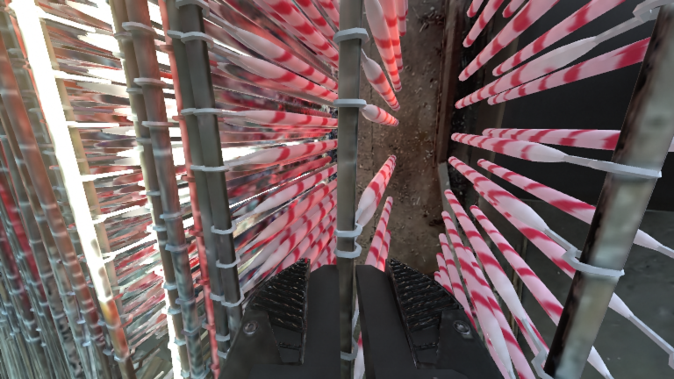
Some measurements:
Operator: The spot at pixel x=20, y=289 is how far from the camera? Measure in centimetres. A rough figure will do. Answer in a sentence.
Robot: It's about 28 centimeters away.
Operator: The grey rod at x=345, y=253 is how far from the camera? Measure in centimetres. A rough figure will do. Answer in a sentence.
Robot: It's about 12 centimeters away.
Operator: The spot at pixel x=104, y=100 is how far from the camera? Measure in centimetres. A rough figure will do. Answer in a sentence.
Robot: It's about 24 centimeters away.
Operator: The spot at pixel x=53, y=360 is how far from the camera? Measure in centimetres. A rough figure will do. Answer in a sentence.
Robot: It's about 29 centimeters away.
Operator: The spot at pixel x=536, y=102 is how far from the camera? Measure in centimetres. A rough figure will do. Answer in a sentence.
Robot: It's about 41 centimeters away.
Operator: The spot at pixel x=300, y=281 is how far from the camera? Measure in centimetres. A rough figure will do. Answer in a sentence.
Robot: It's about 10 centimeters away.
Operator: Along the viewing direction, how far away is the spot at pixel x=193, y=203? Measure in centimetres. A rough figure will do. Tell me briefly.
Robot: 16 centimeters, roughly.
